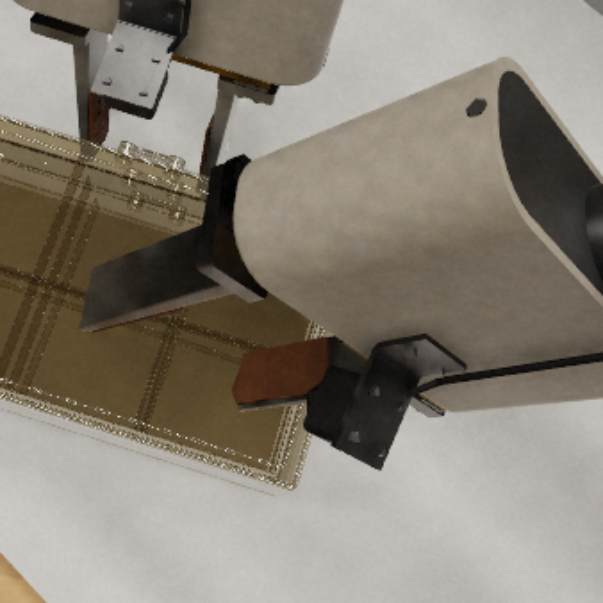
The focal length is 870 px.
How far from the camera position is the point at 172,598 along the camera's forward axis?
0.470 meters

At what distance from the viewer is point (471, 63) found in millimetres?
571

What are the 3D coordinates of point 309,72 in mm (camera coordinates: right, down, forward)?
(3, -100, 378)

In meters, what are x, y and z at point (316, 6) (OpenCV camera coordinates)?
(0.006, -0.117, 0.346)

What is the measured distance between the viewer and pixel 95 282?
0.329 m

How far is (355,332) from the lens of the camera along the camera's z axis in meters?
0.281

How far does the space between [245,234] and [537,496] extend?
32.3 cm

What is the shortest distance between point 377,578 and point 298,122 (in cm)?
27.4

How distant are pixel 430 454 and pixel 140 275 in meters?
0.254

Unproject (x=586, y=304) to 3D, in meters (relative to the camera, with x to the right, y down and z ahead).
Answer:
(0.077, 0.001, 0.247)

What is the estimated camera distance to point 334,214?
23.3cm

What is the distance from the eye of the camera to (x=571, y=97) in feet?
1.878

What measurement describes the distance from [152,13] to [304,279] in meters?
0.168

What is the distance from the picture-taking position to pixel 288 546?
1.588 feet

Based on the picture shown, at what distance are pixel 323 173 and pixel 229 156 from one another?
0.309 metres

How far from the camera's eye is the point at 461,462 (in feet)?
1.662

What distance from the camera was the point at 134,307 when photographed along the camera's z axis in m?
0.305
